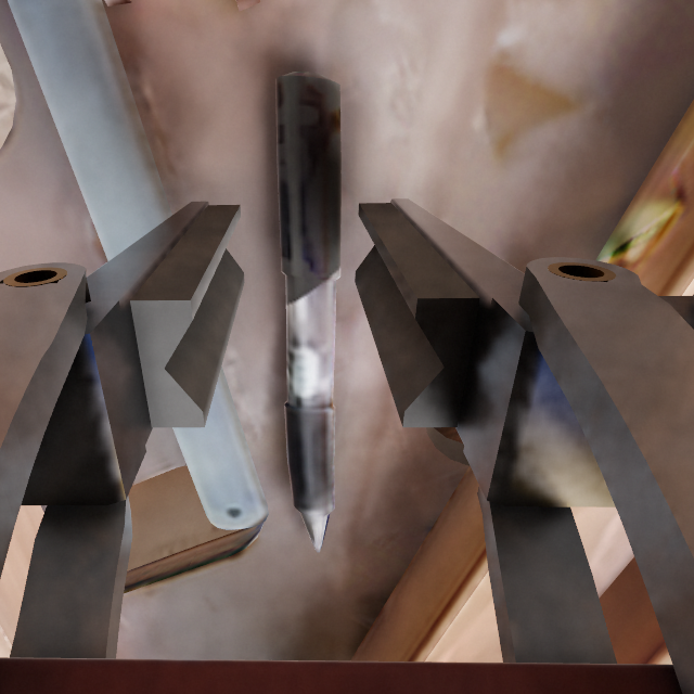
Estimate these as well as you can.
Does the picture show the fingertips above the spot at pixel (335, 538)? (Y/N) Y
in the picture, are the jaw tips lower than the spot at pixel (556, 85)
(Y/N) Y
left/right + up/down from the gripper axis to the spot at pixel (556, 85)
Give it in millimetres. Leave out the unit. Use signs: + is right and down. (+63, -34)
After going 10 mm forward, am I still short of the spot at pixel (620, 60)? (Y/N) Y
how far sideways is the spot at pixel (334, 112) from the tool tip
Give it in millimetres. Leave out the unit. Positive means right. +8
